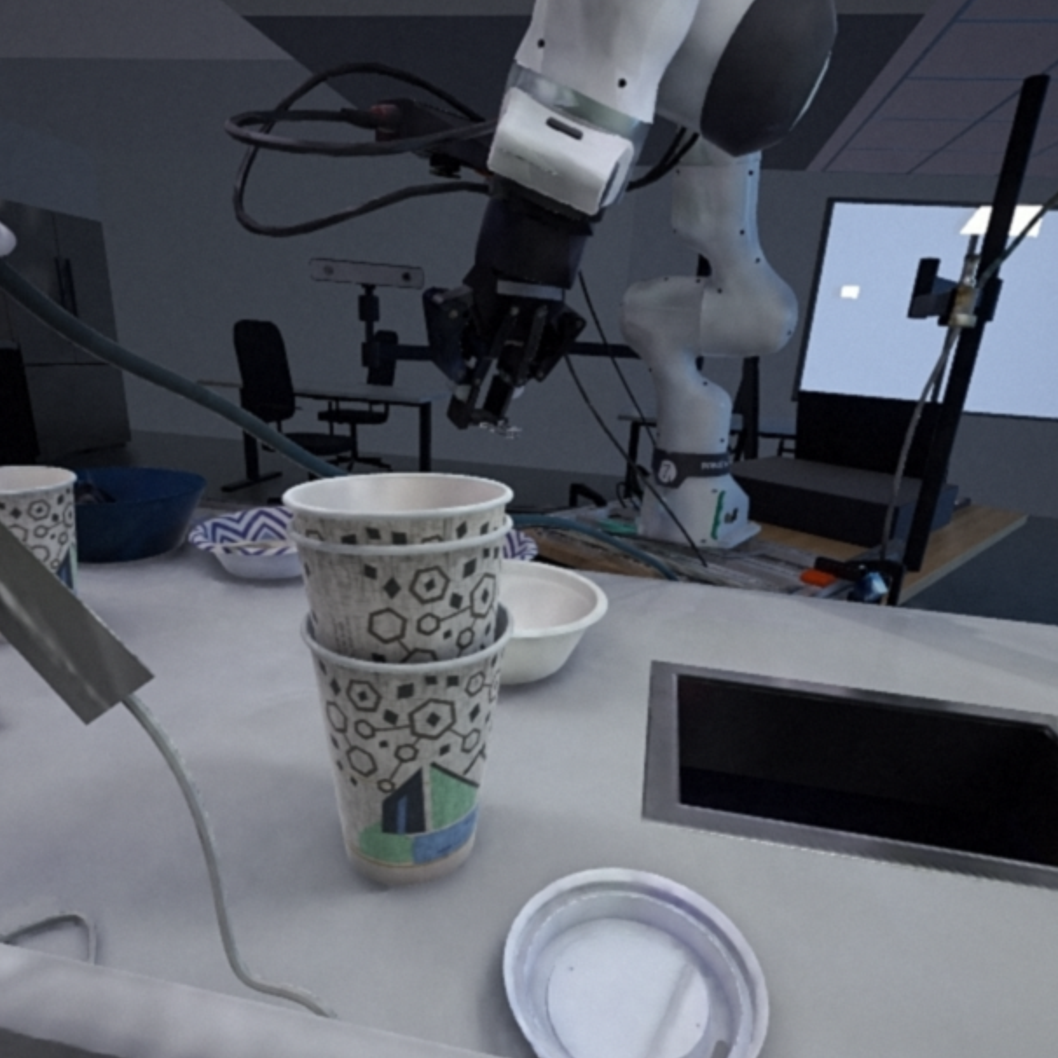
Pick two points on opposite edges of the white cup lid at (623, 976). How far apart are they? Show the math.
True size ≈ 9.4 cm
Opposite edges: (504, 949), (768, 1009)
Size in pixels = √((768 − 504)² + (1009 − 949)²) = 271 px
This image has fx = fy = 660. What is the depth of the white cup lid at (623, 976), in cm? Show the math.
Distance = focal length × true size / size in pixels = 660 × 9.4 / 271 = 22.9 cm
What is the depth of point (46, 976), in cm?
13.1
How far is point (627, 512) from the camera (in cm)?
130.1
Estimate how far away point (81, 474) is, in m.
0.711
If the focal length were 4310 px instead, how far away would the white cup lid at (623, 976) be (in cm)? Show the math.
Distance = focal length × true size / size in pixels = 4310 × 9.4 / 271 = 149.5 cm
